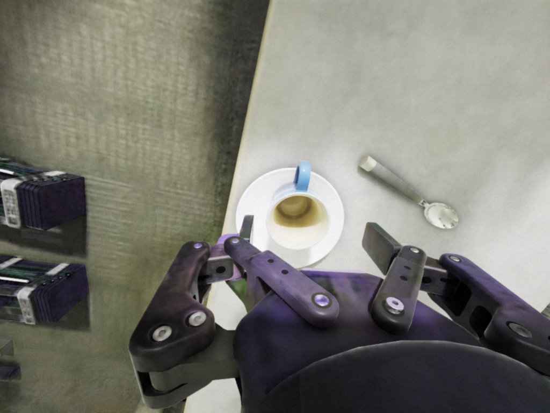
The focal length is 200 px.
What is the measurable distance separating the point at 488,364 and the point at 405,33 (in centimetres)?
29.3

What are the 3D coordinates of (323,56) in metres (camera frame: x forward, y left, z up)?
(0.219, -0.052, 0.161)

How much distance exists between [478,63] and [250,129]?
26.2 centimetres

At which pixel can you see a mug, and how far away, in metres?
(303, 217), 0.256 metres

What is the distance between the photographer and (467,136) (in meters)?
0.251

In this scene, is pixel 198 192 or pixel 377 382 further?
pixel 198 192

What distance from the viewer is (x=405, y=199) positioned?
27.6 cm

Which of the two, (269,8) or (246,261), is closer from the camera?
(246,261)

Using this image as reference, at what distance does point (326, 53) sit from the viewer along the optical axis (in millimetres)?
218

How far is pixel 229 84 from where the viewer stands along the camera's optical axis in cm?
61.1

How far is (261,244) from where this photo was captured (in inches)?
11.10

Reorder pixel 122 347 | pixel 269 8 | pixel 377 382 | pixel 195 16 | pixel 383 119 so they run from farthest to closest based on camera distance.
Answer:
pixel 122 347
pixel 195 16
pixel 383 119
pixel 269 8
pixel 377 382

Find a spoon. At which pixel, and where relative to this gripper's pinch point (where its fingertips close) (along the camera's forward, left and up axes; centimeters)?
(439, 215), offset (11.2, -20.0, 0.1)

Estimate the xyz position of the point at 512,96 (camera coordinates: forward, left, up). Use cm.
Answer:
(23.7, -27.6, 12.8)

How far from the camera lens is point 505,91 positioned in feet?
0.772

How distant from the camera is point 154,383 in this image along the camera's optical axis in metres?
0.061

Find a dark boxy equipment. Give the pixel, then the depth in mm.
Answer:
(53, 297), 686 mm

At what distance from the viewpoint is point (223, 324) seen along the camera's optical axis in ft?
1.118

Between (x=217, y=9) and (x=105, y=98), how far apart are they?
414mm
